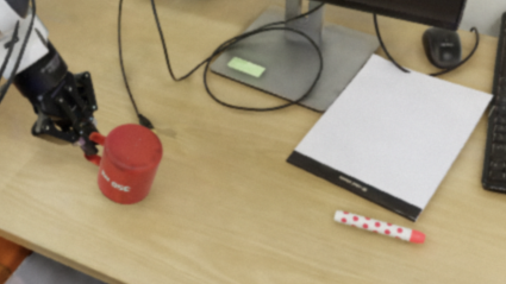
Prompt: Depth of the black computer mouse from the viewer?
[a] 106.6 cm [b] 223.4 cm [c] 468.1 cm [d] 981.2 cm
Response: [a] 106.6 cm

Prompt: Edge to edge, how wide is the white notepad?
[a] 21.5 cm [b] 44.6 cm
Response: [a] 21.5 cm

